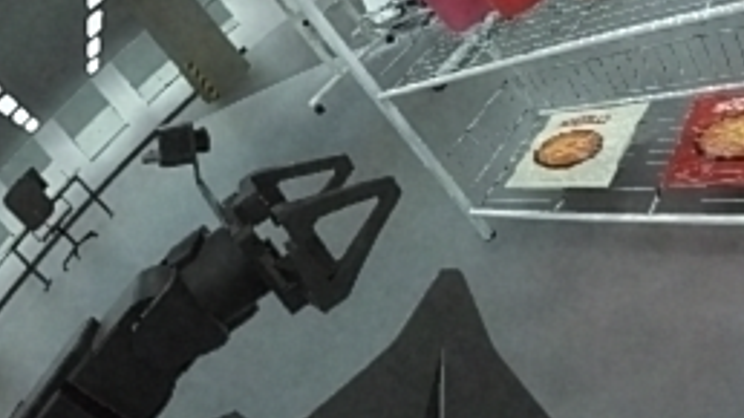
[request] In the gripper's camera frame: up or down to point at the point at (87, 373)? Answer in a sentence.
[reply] It has to go down to point at the point at (87, 373).
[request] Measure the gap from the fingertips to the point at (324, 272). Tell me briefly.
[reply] 201 mm away.
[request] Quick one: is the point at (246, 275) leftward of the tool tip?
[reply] Yes.
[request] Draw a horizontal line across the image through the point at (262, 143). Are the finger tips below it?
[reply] Yes.
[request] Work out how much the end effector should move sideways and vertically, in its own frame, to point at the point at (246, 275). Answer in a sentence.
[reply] The in-plane displacement from the gripper axis to the point at (246, 275) amounts to 131 mm left and 141 mm down.
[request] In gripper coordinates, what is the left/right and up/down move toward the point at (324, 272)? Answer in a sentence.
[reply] Aligning the claw with the point at (324, 272) in the end effector's frame takes 76 mm left and 127 mm down.
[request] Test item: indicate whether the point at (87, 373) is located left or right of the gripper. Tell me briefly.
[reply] Confirmed: left.
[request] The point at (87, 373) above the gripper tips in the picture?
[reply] No.
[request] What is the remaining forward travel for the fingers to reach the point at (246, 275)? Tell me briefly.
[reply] 140 mm or so.
